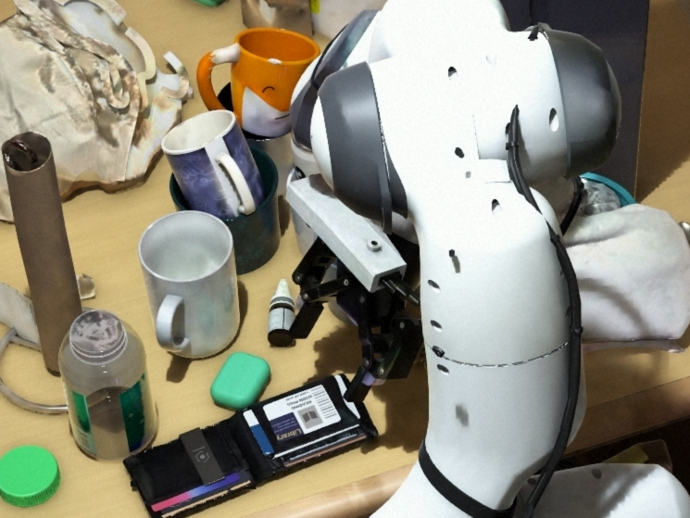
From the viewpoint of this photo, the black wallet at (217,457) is 2.7 m away.
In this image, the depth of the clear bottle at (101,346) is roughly 2.6 m.
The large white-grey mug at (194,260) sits 2.8 m from the camera.
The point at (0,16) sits 3.1 m from the camera.
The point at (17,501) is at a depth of 2.6 m.
